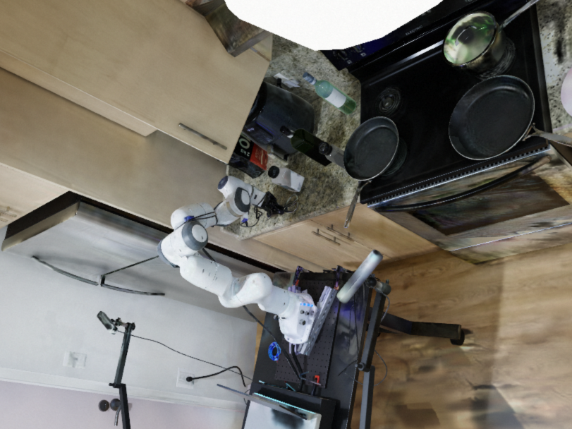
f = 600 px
Relative to the camera, the fridge door at pixel <78, 239> sits at a depth of 270 centimetres.
Seen from the camera, of the light green bottle at pixel <337, 96> and the pot at pixel <487, 64> the further one is the light green bottle.
Comparing how far the black frying pan at pixel <499, 117> and the point at <109, 258> are from the camera, the nearer is the black frying pan at pixel <499, 117>.
